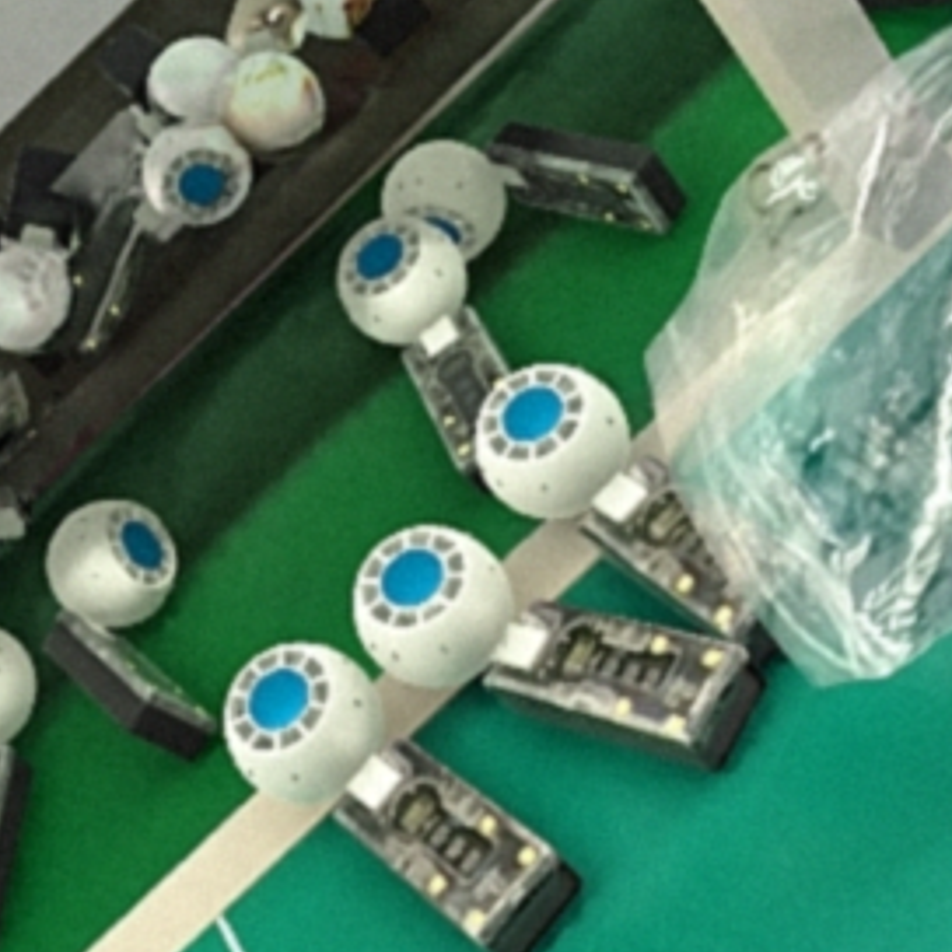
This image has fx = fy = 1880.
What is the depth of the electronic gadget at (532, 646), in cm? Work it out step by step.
Physical size ≈ 16.7 cm
Edges: (357, 575), (741, 732)
Size in the image = √((741 − 357)² + (732 − 575)²) = 415 px
Depth = focal length × physical size / size in the image = 1880 × 16.7 / 415 = 75.7 cm
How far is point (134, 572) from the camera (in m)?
0.946
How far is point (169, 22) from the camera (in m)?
1.439
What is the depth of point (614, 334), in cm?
88.9
